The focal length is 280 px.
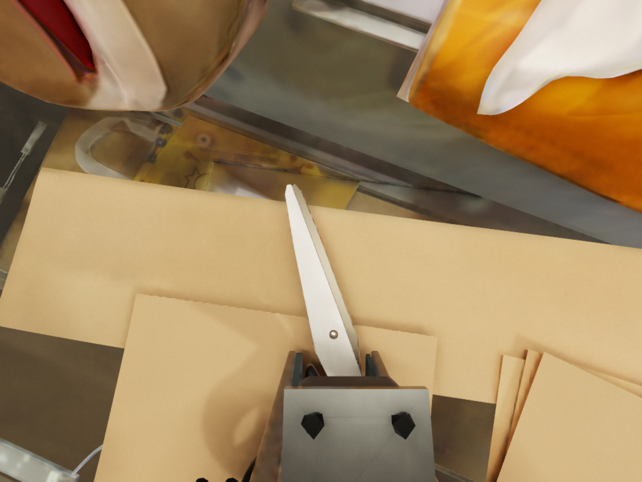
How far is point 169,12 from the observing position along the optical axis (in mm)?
130

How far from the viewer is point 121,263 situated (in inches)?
7.21

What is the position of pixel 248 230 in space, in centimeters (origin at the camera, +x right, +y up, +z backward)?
(-4.8, 0.7, -18.6)

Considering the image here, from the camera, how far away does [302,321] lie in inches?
6.73

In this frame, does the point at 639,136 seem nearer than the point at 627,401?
Yes

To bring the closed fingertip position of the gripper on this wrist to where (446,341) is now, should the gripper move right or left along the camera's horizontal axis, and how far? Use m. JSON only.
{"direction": "right", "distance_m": 0.071}

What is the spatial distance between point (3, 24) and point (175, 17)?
6.3cm

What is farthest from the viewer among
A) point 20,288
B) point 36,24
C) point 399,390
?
point 20,288

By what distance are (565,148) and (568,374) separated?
127 mm

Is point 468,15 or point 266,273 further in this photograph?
point 266,273

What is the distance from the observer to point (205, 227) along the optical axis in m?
0.186

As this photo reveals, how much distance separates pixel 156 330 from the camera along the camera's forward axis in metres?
0.171

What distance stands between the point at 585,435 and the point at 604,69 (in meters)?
0.185

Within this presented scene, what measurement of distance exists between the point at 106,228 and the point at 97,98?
7.9 centimetres

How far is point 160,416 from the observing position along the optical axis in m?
0.165

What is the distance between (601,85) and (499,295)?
0.116 metres

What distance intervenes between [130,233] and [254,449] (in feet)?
0.507

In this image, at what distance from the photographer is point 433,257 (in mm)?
182

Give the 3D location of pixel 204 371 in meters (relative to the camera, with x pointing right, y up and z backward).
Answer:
(-0.069, -0.078, -0.168)

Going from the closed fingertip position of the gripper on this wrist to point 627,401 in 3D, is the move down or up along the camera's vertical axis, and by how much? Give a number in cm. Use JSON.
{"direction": "down", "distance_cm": 2.2}

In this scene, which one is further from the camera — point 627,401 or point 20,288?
point 20,288

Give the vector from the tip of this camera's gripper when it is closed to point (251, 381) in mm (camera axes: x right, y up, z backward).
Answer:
(-48, -15, -19)

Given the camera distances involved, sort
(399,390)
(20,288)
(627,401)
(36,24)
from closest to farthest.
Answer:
(399,390), (36,24), (627,401), (20,288)

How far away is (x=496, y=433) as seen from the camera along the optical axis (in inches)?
6.45

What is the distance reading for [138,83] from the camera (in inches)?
5.85

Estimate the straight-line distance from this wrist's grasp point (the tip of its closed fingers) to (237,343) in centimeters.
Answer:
6.1

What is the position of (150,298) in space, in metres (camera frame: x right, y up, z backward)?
(-0.105, -0.035, -0.173)
